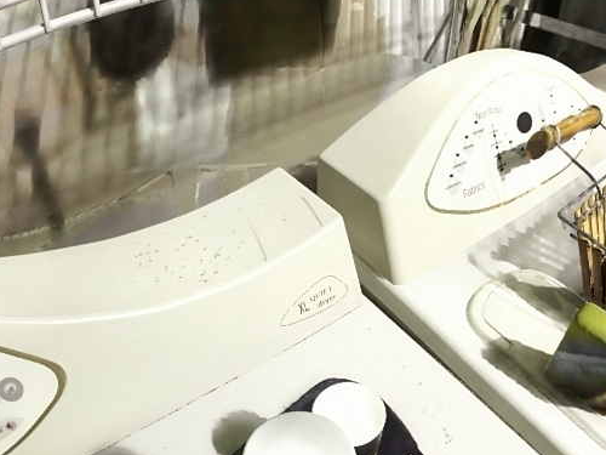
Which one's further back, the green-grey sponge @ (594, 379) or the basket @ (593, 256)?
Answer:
basket
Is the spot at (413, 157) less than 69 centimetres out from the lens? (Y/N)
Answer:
Y
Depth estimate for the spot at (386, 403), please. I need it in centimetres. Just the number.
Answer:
37
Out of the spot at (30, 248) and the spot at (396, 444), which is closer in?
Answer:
spot at (396, 444)
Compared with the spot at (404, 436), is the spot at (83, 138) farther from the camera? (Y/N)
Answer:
Y
